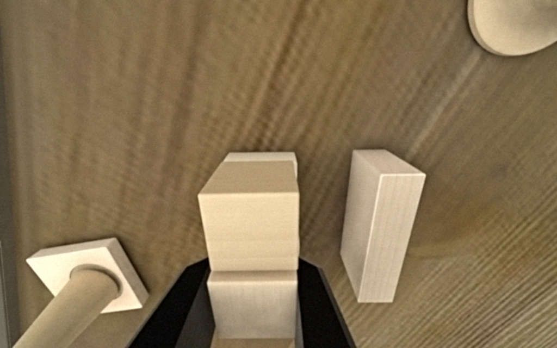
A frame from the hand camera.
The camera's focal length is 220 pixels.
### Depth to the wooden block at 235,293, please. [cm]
6.9 centimeters

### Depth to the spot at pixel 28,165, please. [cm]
10.3 centimeters

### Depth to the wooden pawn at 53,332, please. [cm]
8.9 centimeters

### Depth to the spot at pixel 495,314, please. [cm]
14.1 centimeters

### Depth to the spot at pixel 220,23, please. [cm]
8.1 centimeters

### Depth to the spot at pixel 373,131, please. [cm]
9.7 centimeters

